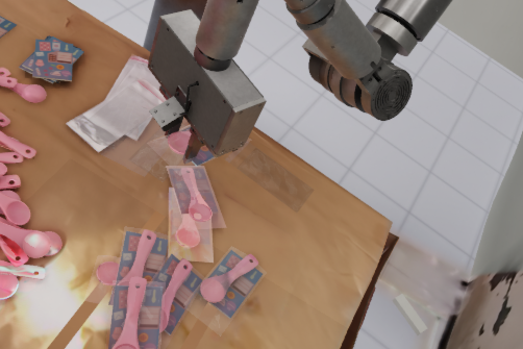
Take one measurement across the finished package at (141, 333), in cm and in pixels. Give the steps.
Physical size ≈ 6.7 cm
Opposite edges: (107, 331), (161, 335)
Size in pixels = sqrt((161 - 107)^2 + (335 - 331)^2) = 54 px
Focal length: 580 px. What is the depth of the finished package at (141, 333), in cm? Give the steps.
Depth = focal length * physical size / size in pixels = 580 * 6.7 / 54 = 72.0 cm
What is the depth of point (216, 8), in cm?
56.5
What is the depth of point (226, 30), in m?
0.578
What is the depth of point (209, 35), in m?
0.588
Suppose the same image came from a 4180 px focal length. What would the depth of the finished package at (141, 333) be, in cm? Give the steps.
Depth = focal length * physical size / size in pixels = 4180 * 6.7 / 54 = 518.6 cm
